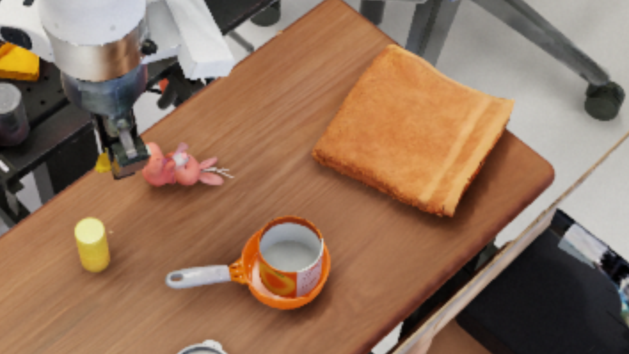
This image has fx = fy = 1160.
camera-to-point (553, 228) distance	4.3 ft.
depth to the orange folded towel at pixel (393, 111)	4.2 ft.
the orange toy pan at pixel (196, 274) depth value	3.7 ft.
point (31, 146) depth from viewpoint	4.3 ft.
